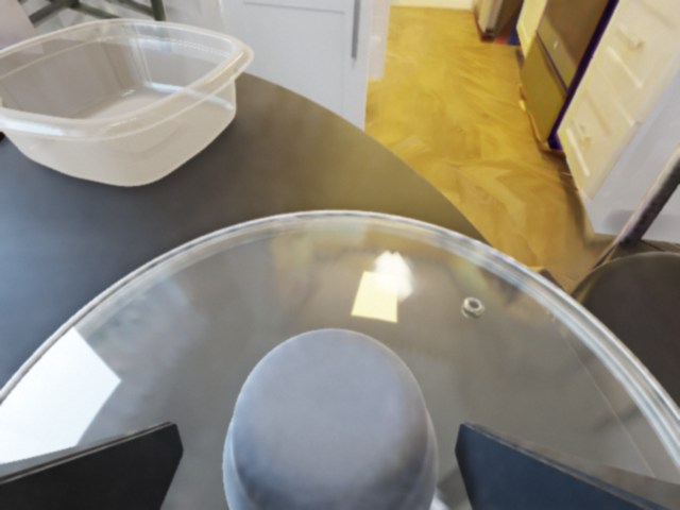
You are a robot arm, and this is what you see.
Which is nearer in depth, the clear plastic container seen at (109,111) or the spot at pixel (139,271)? the spot at pixel (139,271)
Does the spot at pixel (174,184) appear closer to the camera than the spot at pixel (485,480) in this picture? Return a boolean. false
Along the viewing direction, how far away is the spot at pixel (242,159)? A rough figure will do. 28 centimetres
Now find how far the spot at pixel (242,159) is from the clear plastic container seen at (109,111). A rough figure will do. 15 centimetres
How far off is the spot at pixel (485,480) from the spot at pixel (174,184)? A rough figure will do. 25 centimetres
